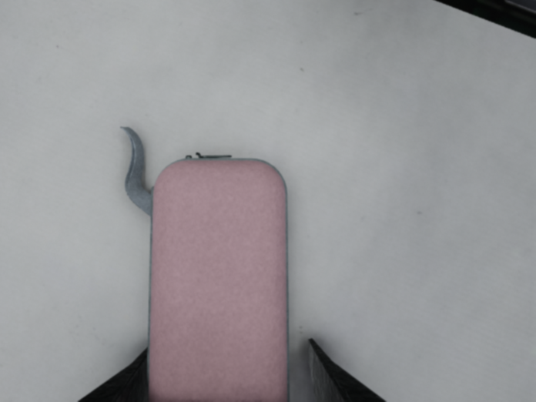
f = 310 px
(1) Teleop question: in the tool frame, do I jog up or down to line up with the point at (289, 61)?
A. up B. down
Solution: A
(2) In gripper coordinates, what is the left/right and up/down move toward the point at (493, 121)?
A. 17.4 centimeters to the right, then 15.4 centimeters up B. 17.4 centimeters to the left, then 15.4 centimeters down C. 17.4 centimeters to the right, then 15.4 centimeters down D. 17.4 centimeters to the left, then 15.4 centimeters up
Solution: A
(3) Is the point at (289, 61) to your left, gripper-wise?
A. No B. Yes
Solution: A
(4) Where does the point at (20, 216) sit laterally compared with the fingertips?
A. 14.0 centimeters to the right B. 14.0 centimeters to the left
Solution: B
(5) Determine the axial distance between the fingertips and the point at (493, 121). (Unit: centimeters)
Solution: 0.9 centimeters.
